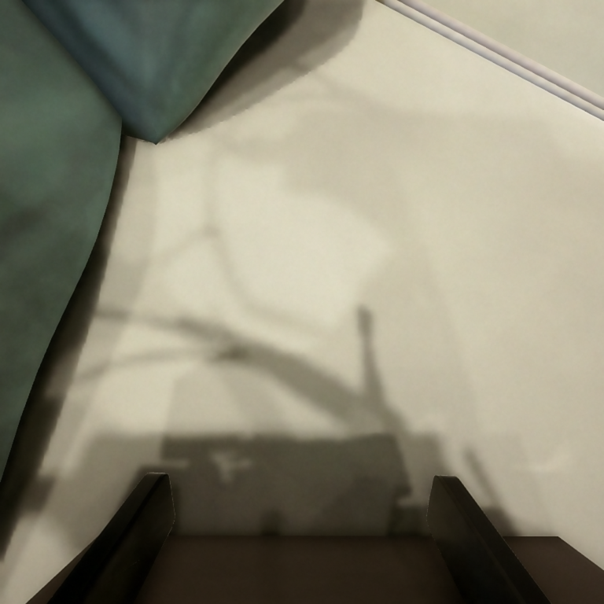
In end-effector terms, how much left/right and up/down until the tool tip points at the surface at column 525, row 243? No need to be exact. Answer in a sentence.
Before approaching the surface at column 525, row 243, the arm must first move 0.11 metres right and 0.09 metres up.
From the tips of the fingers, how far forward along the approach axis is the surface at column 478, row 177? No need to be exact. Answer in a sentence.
Depth-wise, along the approach, the surface at column 478, row 177 lies in front of the fingers by 0.05 metres.
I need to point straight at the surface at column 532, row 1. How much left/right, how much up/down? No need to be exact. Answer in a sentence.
Lining up the fingers on the surface at column 532, row 1 means moving them 0.16 metres right and 0.26 metres up.
